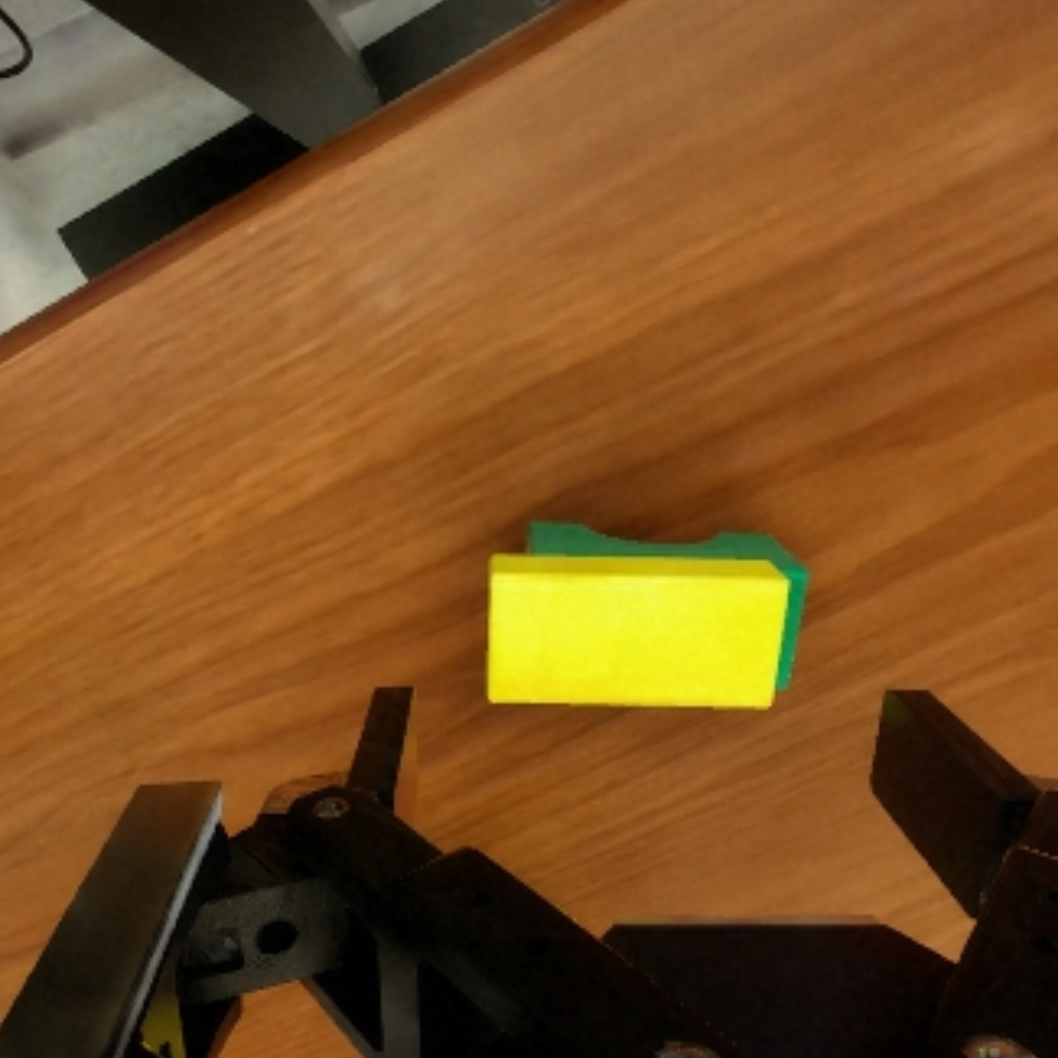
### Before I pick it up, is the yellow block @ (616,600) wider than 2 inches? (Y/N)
N

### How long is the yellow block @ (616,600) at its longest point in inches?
Approximately 2.3 inches

